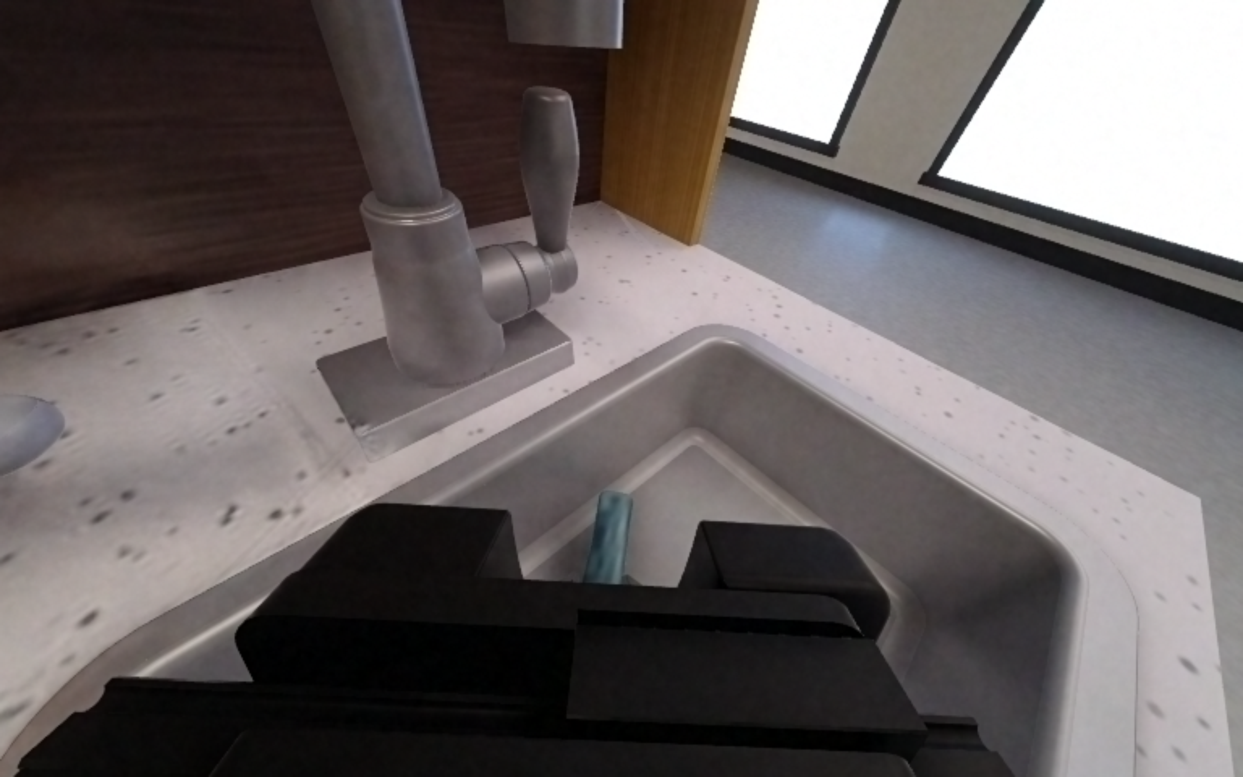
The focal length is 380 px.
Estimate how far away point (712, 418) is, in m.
0.234
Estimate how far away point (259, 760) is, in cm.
2.5
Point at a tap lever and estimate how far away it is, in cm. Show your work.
Position in the image: (547, 175)
Edges: (521, 169), (577, 169)
Span in the image = 577 − 521 = 56 px
Actual span ≈ 2.0 cm
Depth = focal length × actual span ÷ span in the image = 380 × 2.0 ÷ 56 = 13.6 cm
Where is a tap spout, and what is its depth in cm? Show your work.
Position in the image: (369, 62)
Edges: (346, 107), (420, 91)
Span in the image = √((420 − 346)² + (107 − 91)²) = 76 px
Actual span ≈ 1.8 cm
Depth = focal length × actual span ÷ span in the image = 380 × 1.8 ÷ 76 = 9.0 cm
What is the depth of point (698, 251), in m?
0.286
